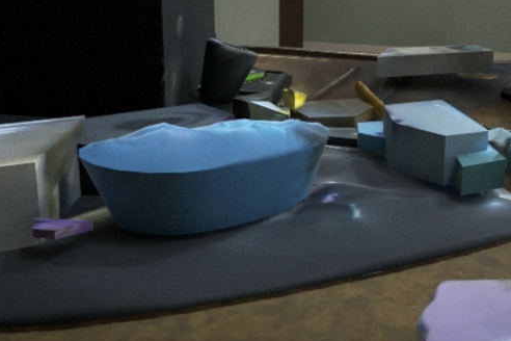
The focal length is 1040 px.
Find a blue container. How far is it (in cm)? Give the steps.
Location: (175, 181)
Edges: (93, 181), (316, 172)
Size in the image = √((316 - 93)² + (181 - 172)²) = 223 px
Physical size ≈ 14.9 cm
Distance = focal length · physical size / size in the image = 1040 · 14.9 / 223 = 69.5 cm
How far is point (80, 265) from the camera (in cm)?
62.1
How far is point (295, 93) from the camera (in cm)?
88.0
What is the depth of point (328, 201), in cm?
71.6
